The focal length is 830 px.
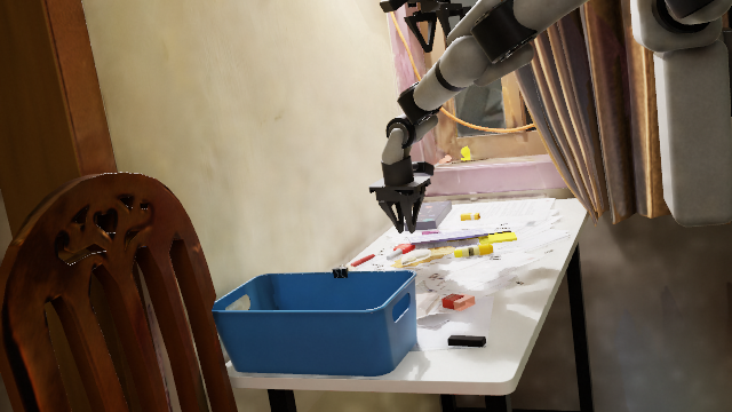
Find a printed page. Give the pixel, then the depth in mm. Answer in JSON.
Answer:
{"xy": [500, 210], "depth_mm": 1892}

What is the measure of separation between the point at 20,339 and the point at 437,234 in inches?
41.35

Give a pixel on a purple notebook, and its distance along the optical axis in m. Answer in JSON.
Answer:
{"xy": [414, 240], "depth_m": 1.670}

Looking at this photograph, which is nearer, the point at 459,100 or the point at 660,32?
the point at 660,32

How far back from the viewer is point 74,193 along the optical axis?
90.9 cm

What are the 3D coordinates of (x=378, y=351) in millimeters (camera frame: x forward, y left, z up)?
(1080, -16, -190)

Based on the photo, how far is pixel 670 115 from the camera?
50.24 inches

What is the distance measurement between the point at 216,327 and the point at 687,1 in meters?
0.792

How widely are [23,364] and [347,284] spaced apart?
0.534 metres

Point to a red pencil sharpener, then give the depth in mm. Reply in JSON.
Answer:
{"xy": [447, 301], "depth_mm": 1298}

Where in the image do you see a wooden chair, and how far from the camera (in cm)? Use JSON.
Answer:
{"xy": [29, 365], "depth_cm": 81.4}

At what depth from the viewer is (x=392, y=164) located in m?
1.509

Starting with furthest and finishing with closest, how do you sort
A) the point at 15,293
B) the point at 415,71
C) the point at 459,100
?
the point at 459,100 > the point at 415,71 > the point at 15,293

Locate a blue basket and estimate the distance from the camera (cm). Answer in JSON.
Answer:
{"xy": [358, 326], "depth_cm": 107.1}

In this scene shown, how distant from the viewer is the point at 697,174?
1.280 metres

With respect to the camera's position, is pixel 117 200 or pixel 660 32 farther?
pixel 660 32

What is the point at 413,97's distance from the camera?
4.732 ft

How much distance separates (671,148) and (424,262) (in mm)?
499

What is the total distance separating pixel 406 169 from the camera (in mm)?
1517

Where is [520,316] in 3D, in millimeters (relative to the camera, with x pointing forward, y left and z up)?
(1231, -231, -164)

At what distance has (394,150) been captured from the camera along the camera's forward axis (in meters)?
1.488

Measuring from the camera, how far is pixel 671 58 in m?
1.252
